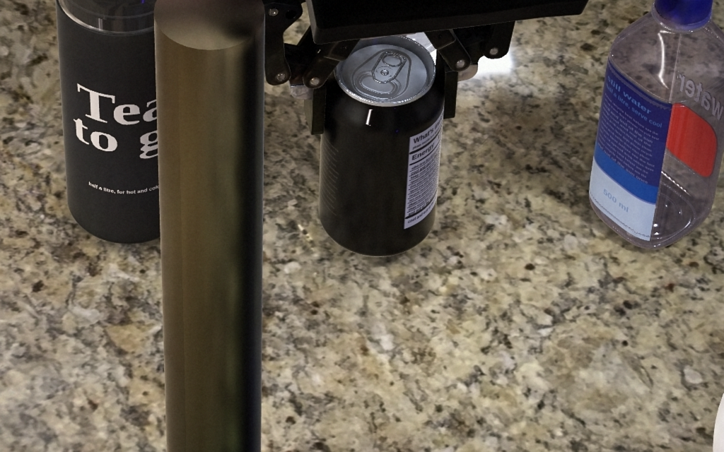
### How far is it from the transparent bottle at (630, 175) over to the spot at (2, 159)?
0.36 m

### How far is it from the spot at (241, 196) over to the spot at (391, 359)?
0.78 m

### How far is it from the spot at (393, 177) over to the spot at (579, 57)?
0.24 m

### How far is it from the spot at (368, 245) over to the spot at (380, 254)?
0.01 m

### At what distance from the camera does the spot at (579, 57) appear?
1.66 m

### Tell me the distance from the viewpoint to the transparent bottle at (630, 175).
1.51 m

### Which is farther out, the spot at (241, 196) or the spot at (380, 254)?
the spot at (380, 254)

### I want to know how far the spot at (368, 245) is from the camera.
1.51 m

